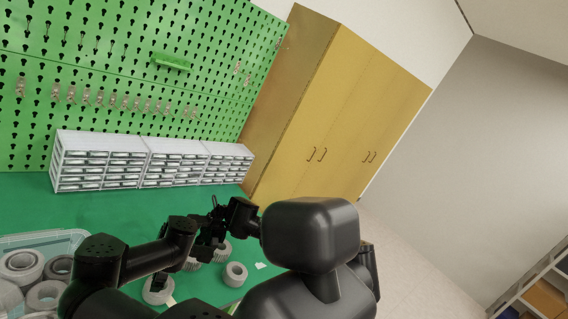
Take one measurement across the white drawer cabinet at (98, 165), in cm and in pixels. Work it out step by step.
Real size ~ 26.1 cm
Edges: (96, 189), (101, 131)
Size in pixels = sqrt((101 - 96)**2 + (189 - 131)**2) = 58 px
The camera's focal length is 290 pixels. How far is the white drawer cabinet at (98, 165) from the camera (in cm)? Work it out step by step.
Distance = focal length * real size / size in pixels = 290 * 26.1 / 58 = 130.5 cm
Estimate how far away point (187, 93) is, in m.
1.490
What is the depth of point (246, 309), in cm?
44.5
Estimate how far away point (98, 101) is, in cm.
124.4
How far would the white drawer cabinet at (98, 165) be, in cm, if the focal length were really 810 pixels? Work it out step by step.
Distance = focal length * real size / size in pixels = 810 * 26.1 / 58 = 364.5 cm
